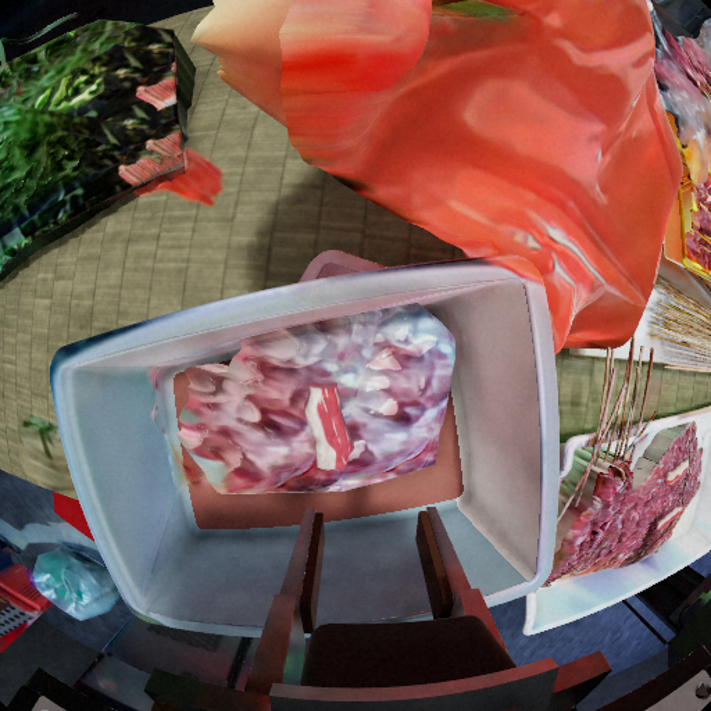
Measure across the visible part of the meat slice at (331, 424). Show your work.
Physical span ≈ 2.0 cm
Opposite edges: (311, 429), (345, 422)
Span in the image = √((345 - 311)² + (429 - 422)²) = 35 px
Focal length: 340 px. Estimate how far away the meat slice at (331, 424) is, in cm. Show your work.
Depth = focal length × physical span / span in the image = 340 × 2.0 / 35 = 19.4 cm
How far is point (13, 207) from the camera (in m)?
0.244
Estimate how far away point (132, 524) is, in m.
0.166
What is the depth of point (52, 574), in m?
0.879
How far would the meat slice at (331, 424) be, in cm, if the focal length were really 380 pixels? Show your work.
Depth = focal length × physical span / span in the image = 380 × 2.0 / 35 = 21.7 cm
